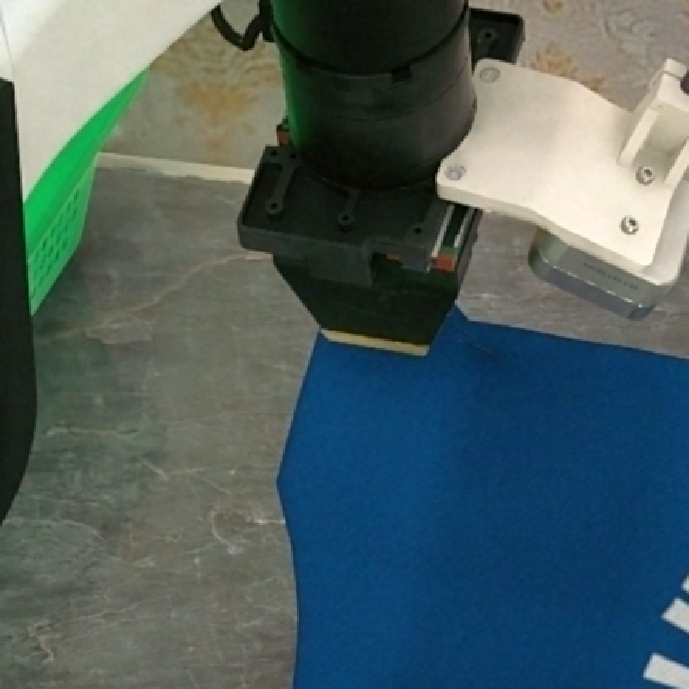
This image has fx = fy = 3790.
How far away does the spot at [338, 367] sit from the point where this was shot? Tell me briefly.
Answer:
About 1.25 meters from the camera.
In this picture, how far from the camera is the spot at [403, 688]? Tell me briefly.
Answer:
Looks like 1.26 meters.
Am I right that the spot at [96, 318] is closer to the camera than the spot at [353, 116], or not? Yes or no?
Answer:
No.
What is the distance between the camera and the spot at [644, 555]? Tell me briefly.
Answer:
Somewhere near 1.23 meters.
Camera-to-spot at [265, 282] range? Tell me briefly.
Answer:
I'd say 1.52 meters.
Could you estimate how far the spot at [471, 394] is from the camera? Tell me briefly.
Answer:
1.24 meters, roughly.
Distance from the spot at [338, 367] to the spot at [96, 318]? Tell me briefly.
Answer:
0.27 meters or so.
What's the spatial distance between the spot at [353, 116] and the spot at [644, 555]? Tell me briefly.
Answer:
Looks like 0.20 meters.
